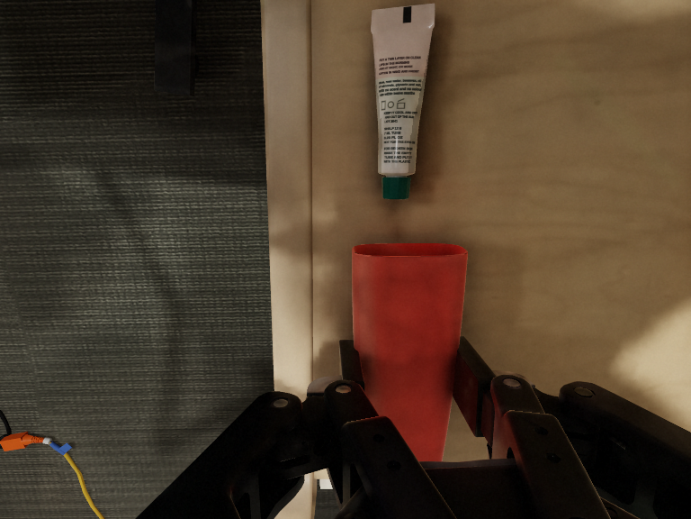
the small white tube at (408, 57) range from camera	0.15m
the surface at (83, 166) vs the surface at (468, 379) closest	the surface at (468, 379)
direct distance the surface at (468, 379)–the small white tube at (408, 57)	0.12m
